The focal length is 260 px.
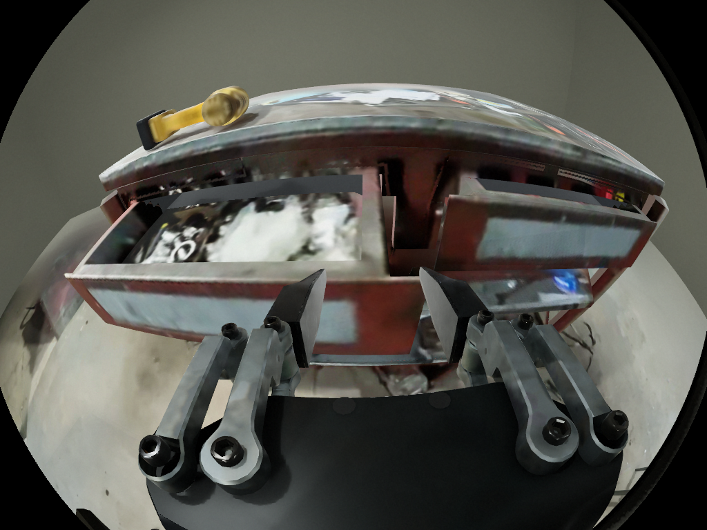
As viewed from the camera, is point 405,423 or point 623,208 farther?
point 623,208

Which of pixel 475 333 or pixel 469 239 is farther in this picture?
pixel 469 239

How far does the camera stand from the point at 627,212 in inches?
10.48

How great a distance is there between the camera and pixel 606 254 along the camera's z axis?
0.32 m

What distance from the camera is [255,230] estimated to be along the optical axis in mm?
339

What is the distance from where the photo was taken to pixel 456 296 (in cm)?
8.9

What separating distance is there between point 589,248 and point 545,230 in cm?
13.1

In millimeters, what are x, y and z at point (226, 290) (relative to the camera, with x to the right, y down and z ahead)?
(-111, 22, 206)

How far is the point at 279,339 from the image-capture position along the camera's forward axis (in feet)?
0.22

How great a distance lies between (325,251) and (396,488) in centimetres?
27.8

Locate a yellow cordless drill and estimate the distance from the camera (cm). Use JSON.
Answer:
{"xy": [159, 125], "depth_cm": 29.0}

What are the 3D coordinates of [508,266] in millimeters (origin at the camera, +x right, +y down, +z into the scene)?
(241, 2, 351)

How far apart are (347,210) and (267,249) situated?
12.7 cm

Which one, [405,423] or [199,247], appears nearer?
[405,423]

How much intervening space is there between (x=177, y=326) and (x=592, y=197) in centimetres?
83.9

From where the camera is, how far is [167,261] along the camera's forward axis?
1.000 feet

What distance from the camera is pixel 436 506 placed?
25 mm

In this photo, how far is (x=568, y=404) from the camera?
34 mm
